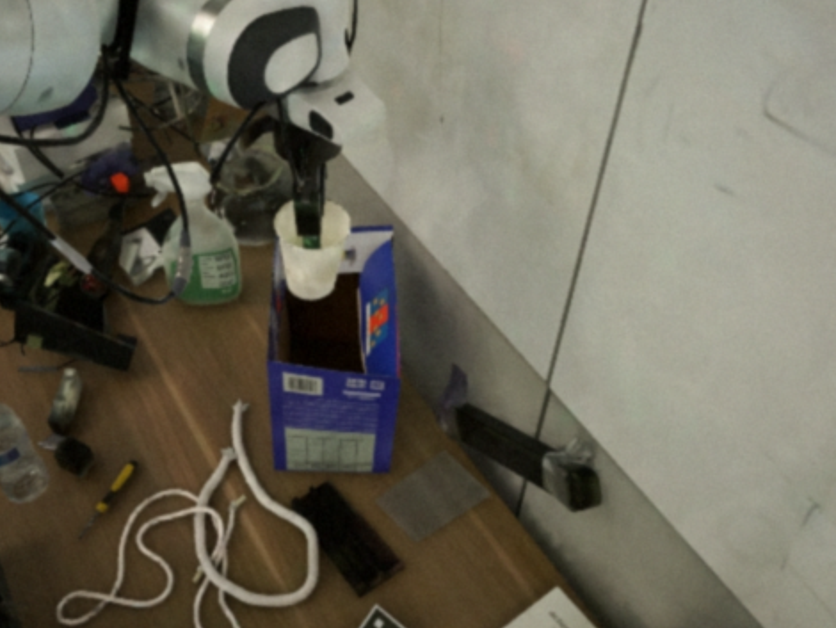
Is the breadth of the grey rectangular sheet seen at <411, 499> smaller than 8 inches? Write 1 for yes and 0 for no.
1

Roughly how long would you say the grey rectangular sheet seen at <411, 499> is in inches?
5.0 inches or so.

